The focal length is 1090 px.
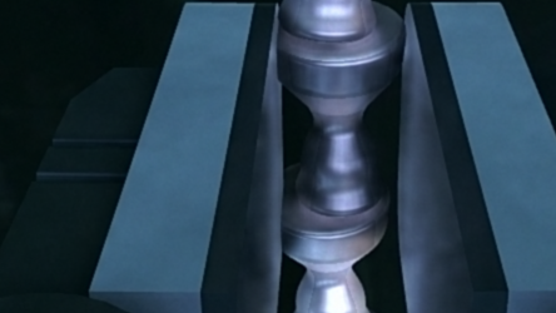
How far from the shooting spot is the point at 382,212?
87 millimetres

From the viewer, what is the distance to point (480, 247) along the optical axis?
52mm

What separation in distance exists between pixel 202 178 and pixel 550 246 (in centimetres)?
1.8

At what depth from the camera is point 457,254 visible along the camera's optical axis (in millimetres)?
54

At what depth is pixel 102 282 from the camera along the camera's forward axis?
5.0 centimetres

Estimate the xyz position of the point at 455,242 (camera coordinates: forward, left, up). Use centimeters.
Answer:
(5.5, -0.9, -0.4)

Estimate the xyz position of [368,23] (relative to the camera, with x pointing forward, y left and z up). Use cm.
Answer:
(7.7, -0.6, 1.0)

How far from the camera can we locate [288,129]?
254mm

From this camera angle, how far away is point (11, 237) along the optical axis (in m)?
0.06

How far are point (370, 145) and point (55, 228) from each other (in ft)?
0.10

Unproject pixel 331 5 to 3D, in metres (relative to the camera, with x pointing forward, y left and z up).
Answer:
(0.076, -0.004, 0.011)

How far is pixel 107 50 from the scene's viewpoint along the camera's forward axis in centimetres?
24.5

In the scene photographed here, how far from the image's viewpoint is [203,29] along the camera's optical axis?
0.244ft

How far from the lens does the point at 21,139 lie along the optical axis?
258 mm
